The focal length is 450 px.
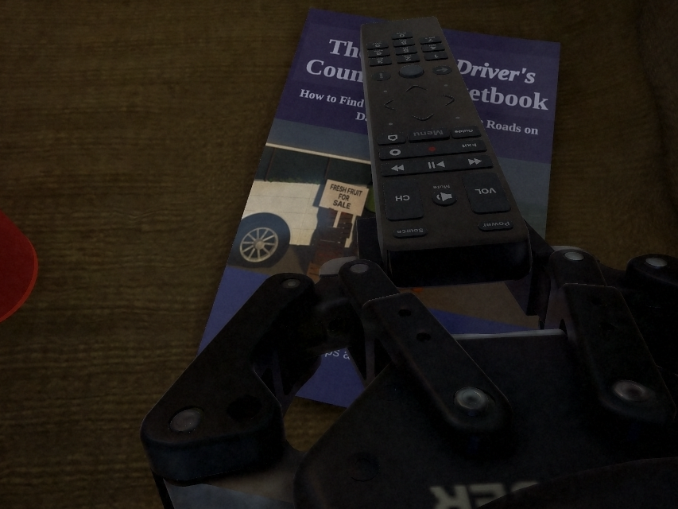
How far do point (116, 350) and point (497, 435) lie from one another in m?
0.203

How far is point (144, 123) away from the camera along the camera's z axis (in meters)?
0.265

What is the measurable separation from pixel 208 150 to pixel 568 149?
0.210 m

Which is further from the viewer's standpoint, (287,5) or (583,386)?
(287,5)

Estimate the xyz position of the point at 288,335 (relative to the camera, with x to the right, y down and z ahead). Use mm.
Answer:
(-13, 21, 119)

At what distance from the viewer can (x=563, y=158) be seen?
0.858 feet

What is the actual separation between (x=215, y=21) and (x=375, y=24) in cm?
11.2

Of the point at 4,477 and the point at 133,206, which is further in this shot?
the point at 133,206

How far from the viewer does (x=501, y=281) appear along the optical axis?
5.14 inches

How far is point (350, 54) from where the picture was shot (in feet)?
0.888

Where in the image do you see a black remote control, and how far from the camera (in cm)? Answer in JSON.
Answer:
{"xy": [454, 173], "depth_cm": 15.1}

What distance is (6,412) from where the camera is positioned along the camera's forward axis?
0.210 m

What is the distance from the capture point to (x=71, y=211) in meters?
0.242

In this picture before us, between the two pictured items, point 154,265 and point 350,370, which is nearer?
point 350,370

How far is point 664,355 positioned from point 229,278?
17.7 cm

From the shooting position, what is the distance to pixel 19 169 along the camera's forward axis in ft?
0.817

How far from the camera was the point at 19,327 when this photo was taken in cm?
22.1

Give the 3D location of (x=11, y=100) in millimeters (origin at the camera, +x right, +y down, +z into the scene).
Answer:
(-190, -89, 266)
